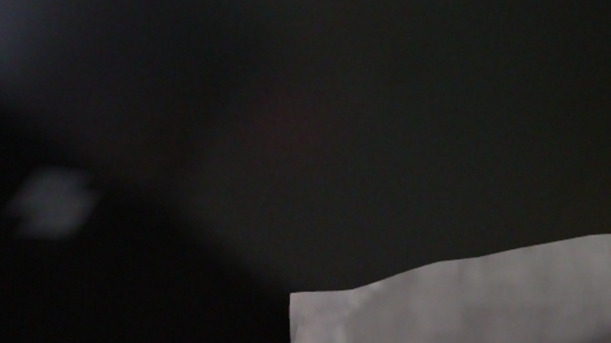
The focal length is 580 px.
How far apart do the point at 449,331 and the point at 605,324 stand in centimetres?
4.3

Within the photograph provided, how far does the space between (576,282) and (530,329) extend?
15 millimetres

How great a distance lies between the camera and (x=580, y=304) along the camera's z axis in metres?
0.128

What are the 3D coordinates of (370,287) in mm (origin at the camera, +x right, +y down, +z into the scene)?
(12, 21, 106)

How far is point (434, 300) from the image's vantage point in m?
0.117

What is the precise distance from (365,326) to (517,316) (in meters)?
0.040

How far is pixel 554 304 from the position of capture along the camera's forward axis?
12.5 cm

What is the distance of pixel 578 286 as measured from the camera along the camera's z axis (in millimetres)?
125

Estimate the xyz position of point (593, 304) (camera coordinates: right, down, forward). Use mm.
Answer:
(66, 30, 129)

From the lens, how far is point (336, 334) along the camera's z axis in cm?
9.8

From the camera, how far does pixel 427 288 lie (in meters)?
0.115

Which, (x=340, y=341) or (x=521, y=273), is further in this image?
(x=521, y=273)

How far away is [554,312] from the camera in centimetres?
12.6

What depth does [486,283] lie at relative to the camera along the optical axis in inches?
4.66

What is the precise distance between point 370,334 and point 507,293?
0.034 m

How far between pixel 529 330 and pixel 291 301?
0.058 m

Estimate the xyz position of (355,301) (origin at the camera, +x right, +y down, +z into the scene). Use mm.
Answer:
(9, 23, 103)

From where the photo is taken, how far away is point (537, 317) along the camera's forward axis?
12.6cm
